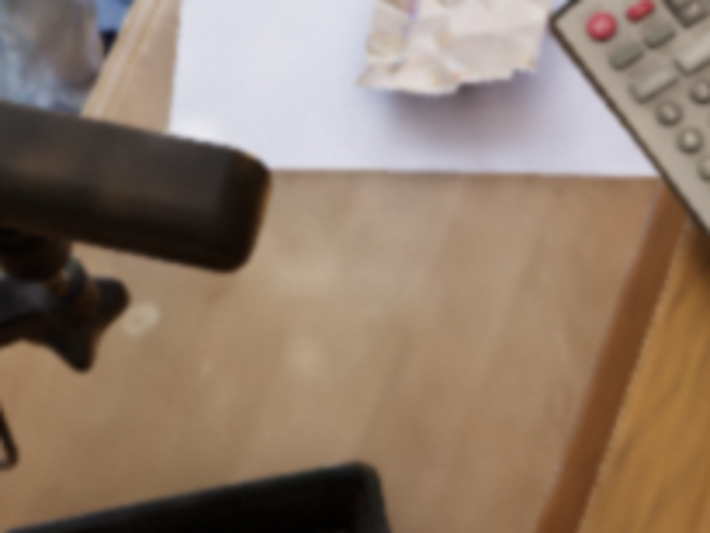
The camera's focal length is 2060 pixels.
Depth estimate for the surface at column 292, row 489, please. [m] approximately 0.888 metres
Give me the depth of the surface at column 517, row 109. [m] approximately 0.993 metres
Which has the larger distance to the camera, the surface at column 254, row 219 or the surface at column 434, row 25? the surface at column 434, row 25
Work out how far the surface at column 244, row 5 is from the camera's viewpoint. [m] approximately 1.027 metres
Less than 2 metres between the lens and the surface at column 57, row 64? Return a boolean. true
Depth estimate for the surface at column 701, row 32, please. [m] approximately 0.519 metres
